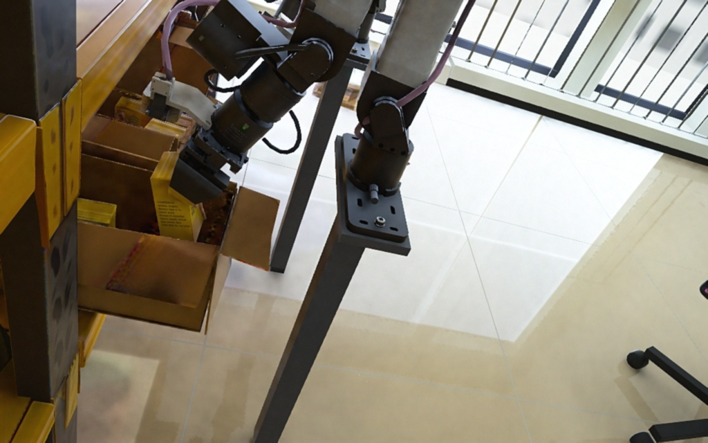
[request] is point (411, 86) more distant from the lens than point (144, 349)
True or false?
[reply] false
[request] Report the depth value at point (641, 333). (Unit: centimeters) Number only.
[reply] 171
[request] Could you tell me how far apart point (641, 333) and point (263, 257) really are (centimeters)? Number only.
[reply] 154
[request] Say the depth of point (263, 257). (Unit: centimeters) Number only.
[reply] 65
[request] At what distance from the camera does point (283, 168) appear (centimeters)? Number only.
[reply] 178
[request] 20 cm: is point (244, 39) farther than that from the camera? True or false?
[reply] true
